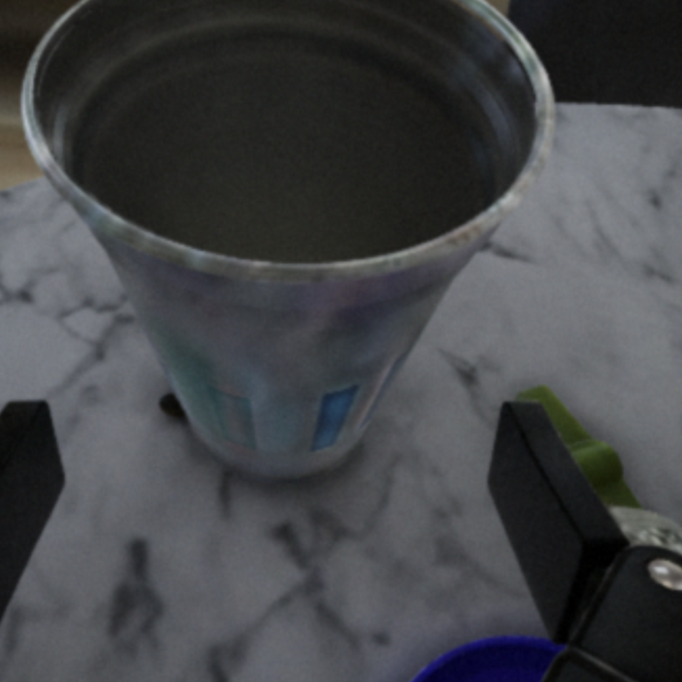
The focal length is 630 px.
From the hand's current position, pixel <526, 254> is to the right.
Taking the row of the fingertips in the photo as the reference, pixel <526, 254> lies above it.
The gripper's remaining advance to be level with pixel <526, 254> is 13 cm.
